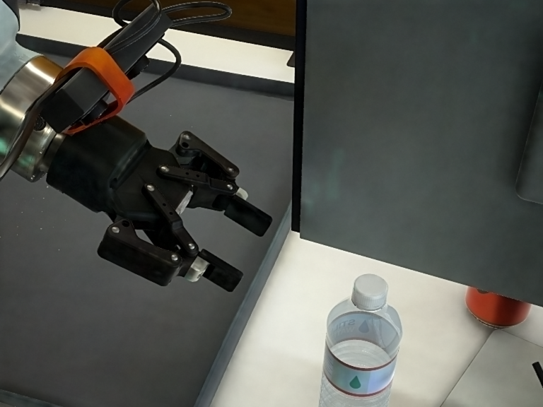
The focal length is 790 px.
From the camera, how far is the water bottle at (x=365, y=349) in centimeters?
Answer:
Roughly 61.4 centimeters from the viewpoint.
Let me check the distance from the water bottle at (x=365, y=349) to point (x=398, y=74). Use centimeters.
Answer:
About 21.9 centimeters apart.
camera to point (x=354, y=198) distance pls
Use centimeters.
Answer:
I'd estimate 72.7 centimeters.
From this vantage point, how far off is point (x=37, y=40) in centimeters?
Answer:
That's 124.9 centimeters.
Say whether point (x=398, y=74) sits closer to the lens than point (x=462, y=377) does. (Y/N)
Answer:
Y
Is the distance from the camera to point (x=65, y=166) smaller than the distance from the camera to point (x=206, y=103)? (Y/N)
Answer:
Y
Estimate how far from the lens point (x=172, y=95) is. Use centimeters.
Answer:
116.4 centimeters, roughly.
